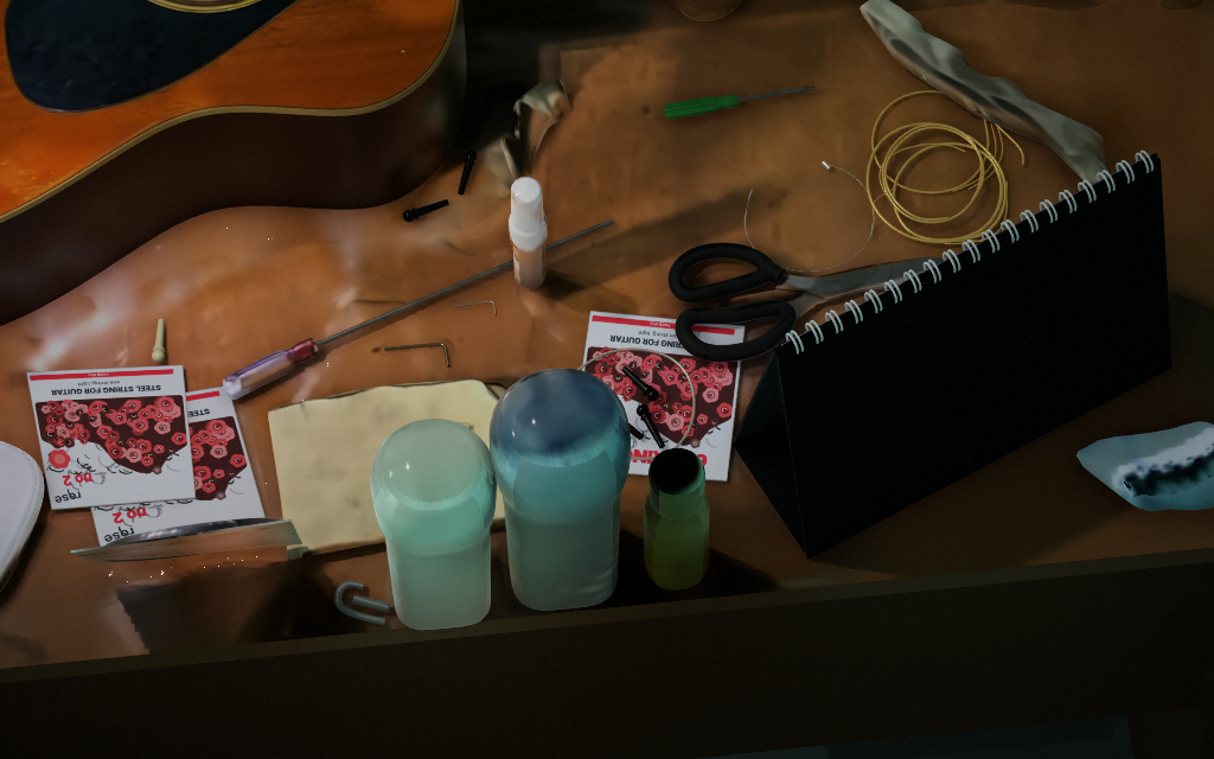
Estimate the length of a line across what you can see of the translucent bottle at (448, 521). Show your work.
Real size ≈ 6.2 cm
Endpoints: (380, 528), (493, 518)
Apparent size = √((493 - 380)² + (528 - 518)²) = 113 px
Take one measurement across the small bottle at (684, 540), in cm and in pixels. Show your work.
Real size ≈ 3.7 cm
Endpoints: (644, 540), (708, 540)
Apparent size = 708 - 644 = 64 px
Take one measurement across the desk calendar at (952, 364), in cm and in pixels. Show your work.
Real size ≈ 27.4 cm
Endpoints: (750, 471), (1165, 252)
Apparent size = √((1165 - 750)² + (471 - 252)²) = 469 px
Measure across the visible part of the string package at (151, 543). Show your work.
Real size ≈ 13.0 cm
Endpoints: (71, 552), (295, 528)
Apparent size = √((295 - 71)² + (552 - 528)²) = 225 px
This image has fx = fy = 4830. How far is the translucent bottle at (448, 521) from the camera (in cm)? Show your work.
Distance from the camera = focal length × real size / apparent size = 4830 × 6.2 / 113 = 265.0 cm
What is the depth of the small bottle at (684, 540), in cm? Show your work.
Distance from the camera = focal length × real size / apparent size = 4830 × 3.7 / 64 = 279.2 cm
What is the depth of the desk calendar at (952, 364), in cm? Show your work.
Distance from the camera = focal length × real size / apparent size = 4830 × 27.4 / 469 = 282.2 cm
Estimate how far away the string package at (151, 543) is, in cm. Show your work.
Distance from the camera = focal length × real size / apparent size = 4830 × 13.0 / 225 = 279.1 cm
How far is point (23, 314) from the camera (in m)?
2.886
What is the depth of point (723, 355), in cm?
285.7
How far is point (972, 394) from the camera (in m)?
2.780
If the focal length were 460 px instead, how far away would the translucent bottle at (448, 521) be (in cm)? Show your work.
Distance from the camera = focal length × real size / apparent size = 460 × 6.2 / 113 = 25.2 cm
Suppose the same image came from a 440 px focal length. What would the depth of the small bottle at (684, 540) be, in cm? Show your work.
Distance from the camera = focal length × real size / apparent size = 440 × 3.7 / 64 = 25.4 cm
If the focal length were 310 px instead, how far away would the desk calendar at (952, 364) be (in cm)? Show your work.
Distance from the camera = focal length × real size / apparent size = 310 × 27.4 / 469 = 18.1 cm
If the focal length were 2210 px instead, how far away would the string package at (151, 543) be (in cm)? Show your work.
Distance from the camera = focal length × real size / apparent size = 2210 × 13.0 / 225 = 127.7 cm
